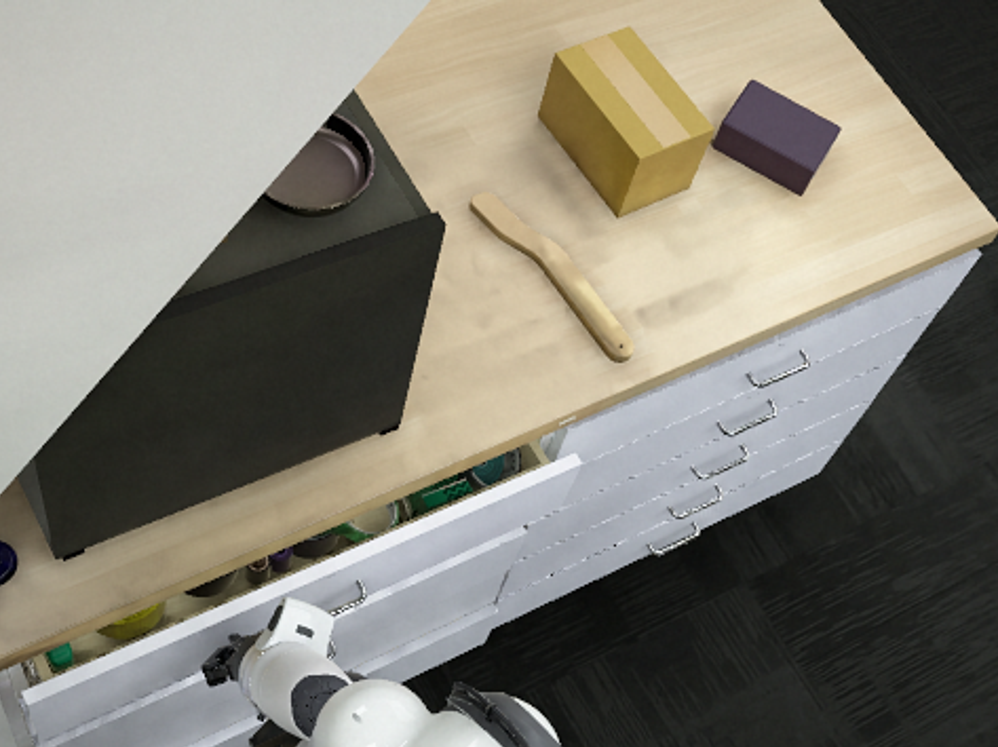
the dark purple box at (796,131) est. width: 0.15 m
the small cardboard box at (625,112) est. width: 0.18 m
distance from camera to the small cardboard box at (625,112): 2.02 m
est. length of the small cardboard box at (625,112): 0.26 m
